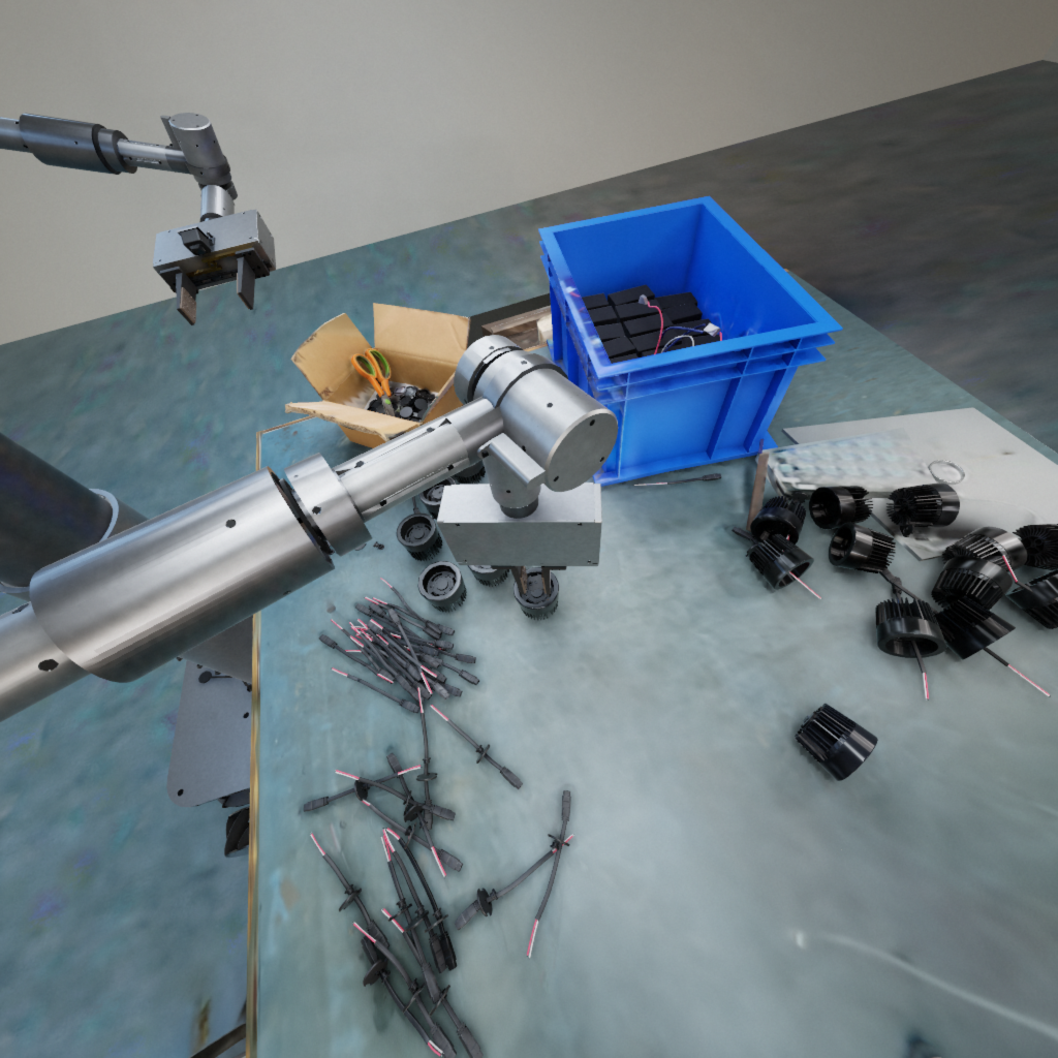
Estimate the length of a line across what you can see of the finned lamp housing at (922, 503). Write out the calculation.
Actual span: about 5.6 cm
Edges: (917, 485), (928, 526)
Span in pixels = sqrt((928 - 917)^2 + (526 - 485)^2) = 42 px
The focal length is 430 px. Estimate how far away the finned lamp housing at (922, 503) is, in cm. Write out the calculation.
Distance from the camera = focal length * actual span / span in pixels = 430 * 5.6 / 42 = 57.3 cm
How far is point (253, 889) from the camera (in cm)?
46.1
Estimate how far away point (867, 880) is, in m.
0.414
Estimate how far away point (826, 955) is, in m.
0.391
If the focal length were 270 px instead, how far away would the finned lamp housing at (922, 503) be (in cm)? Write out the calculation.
Distance from the camera = focal length * actual span / span in pixels = 270 * 5.6 / 42 = 36.0 cm
